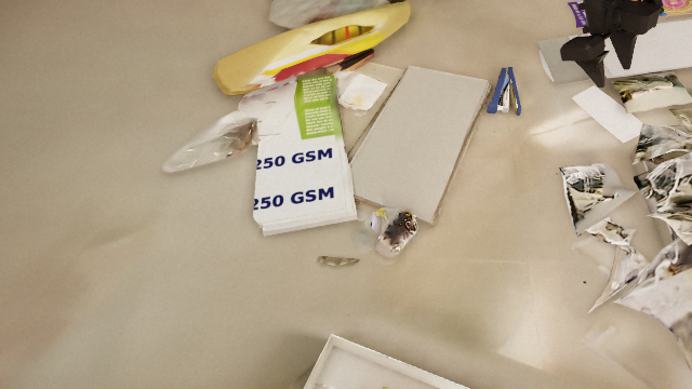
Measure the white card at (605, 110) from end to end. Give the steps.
Physical size ≈ 13.4 cm
Edges: (582, 91), (636, 136)
Apparent size = sqrt((636 - 582)^2 + (136 - 91)^2) = 70 px
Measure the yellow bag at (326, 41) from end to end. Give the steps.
Physical size ≈ 44.1 cm
Edges: (215, 79), (410, 13)
Apparent size = sqrt((410 - 215)^2 + (79 - 13)^2) = 206 px
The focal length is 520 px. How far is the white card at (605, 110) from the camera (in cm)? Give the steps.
Depth = focal length * physical size / apparent size = 520 * 13.4 / 70 = 99.5 cm
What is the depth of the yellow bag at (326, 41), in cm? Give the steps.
Depth = focal length * physical size / apparent size = 520 * 44.1 / 206 = 111.3 cm
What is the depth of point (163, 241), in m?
0.901
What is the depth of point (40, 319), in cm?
83.9
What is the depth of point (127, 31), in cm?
128.1
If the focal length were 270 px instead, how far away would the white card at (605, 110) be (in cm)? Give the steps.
Depth = focal length * physical size / apparent size = 270 * 13.4 / 70 = 51.7 cm
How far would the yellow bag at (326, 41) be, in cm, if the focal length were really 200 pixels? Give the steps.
Depth = focal length * physical size / apparent size = 200 * 44.1 / 206 = 42.8 cm
